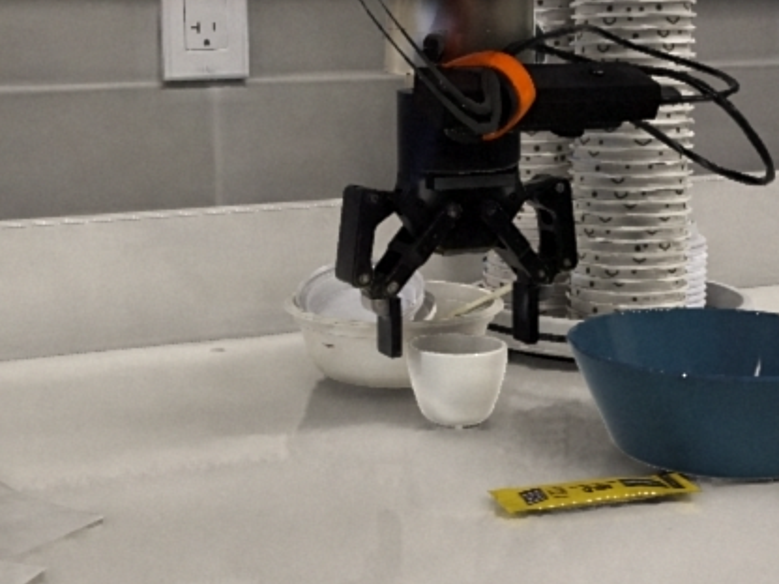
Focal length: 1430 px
the white small cup at (463, 397) est. width:
2.2 inches
